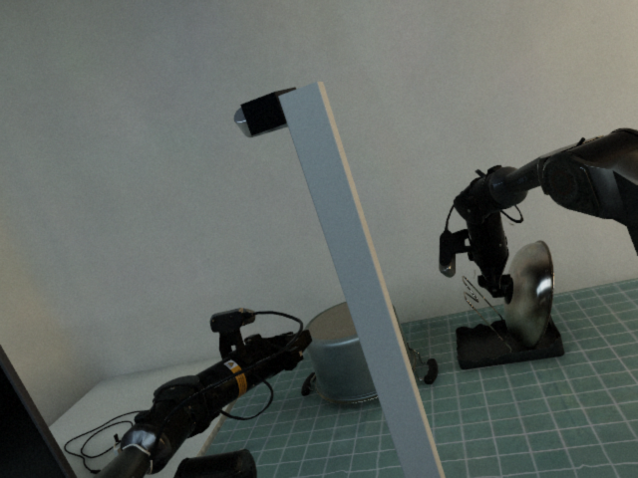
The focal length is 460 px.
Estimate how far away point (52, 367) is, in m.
1.393
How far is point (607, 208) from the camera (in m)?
0.460
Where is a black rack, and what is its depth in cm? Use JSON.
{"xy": [500, 349], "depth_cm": 95.4}
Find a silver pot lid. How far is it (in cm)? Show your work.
Pixel: (533, 307)
Edges: (522, 345), (536, 241)
Apparent span = sqrt((536 - 522)**2 + (345 - 241)**2) = 105 px
True span ~ 20.2 cm
Distance = focal length * true span / apparent span = 460 * 20.2 / 105 = 88.5 cm
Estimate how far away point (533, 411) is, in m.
0.761
